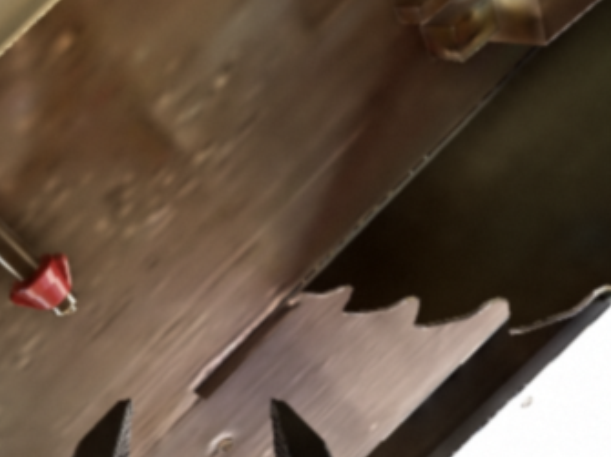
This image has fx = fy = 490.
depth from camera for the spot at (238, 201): 20.3 cm
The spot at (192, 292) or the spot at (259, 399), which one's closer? the spot at (192, 292)
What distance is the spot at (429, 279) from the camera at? 21.3 cm
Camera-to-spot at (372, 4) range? 20.0 cm
